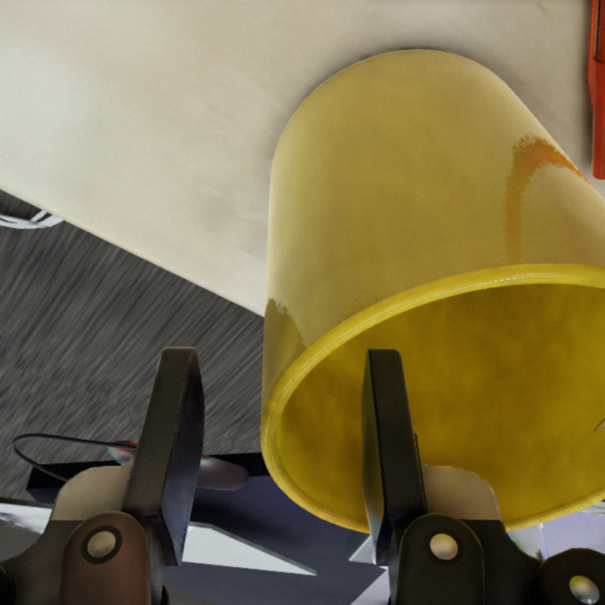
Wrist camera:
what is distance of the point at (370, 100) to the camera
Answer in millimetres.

139 millimetres

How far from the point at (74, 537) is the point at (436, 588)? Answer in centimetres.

5.2 centimetres

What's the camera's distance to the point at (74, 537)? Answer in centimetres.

8.5 centimetres

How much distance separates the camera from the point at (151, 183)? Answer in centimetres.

18.7 centimetres

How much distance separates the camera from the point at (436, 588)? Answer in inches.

3.1 inches

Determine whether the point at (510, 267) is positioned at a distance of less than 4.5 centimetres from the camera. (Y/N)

N

